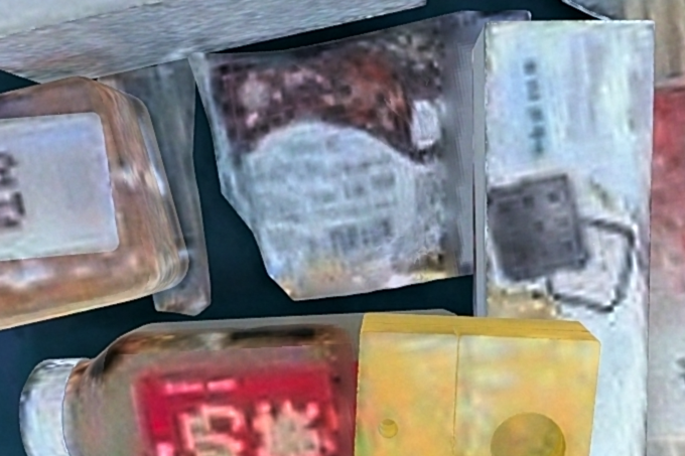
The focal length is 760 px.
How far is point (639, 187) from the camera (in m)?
0.249
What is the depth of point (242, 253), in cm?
30.2
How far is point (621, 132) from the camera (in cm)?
24.8
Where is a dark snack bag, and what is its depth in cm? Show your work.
Pixel: (328, 191)
Edge pixels: (361, 34), (400, 286)
Span in pixels = √((400 - 361)² + (286 - 34)²) = 255 px
Real span ≈ 9.7 cm
Depth = focal length × real span / span in pixels = 760 × 9.7 / 255 = 28.9 cm
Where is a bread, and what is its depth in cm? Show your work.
Pixel: (60, 205)
Edge pixels: (85, 76), (100, 306)
Span in pixels = √((100 - 85)² + (306 - 76)²) = 230 px
Real span ≈ 7.5 cm
Depth = focal length × real span / span in pixels = 760 × 7.5 / 230 = 24.8 cm
